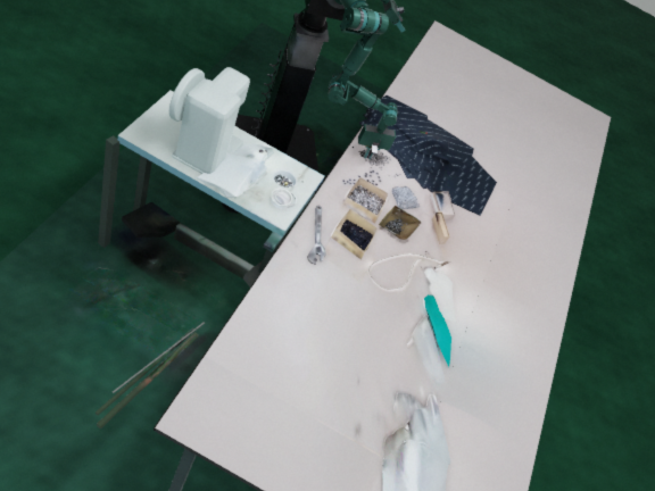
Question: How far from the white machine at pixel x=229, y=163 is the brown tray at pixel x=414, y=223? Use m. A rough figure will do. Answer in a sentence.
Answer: A straight line from the brown tray at pixel x=414, y=223 to the white machine at pixel x=229, y=163 would be 0.8 meters long.

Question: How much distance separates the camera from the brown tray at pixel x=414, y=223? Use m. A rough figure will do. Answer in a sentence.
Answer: The camera sees the brown tray at pixel x=414, y=223 at a depth of 3.0 meters.

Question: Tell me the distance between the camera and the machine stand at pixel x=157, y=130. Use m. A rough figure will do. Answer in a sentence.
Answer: The camera depth at the machine stand at pixel x=157, y=130 is 2.9 meters.

